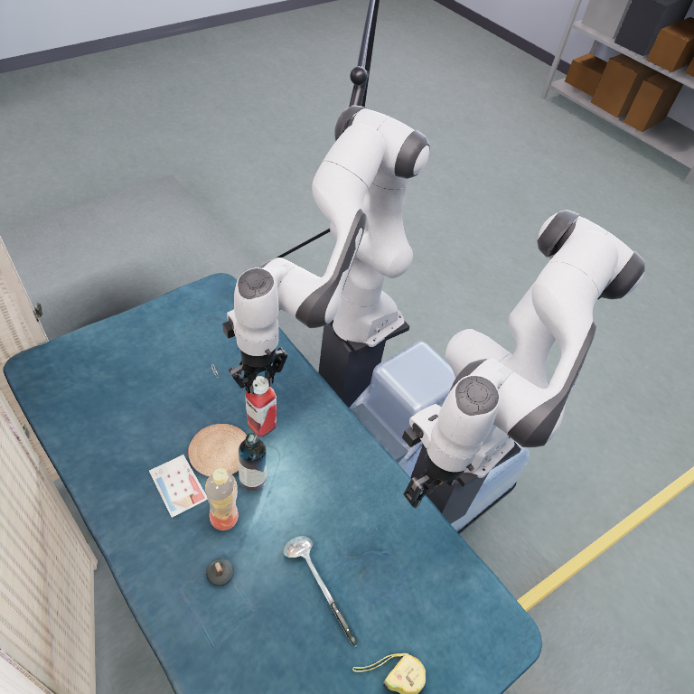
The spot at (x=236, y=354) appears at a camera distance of 5.9 ft.
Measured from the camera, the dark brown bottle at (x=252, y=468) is 4.8 ft away.
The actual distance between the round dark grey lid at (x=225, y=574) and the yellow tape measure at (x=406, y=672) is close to 1.4 ft.
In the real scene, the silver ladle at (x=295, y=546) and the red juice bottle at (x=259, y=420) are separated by 1.0 ft, point to point.
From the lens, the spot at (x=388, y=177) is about 4.8 ft away.
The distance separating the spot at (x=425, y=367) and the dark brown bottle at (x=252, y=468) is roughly 2.0 ft.
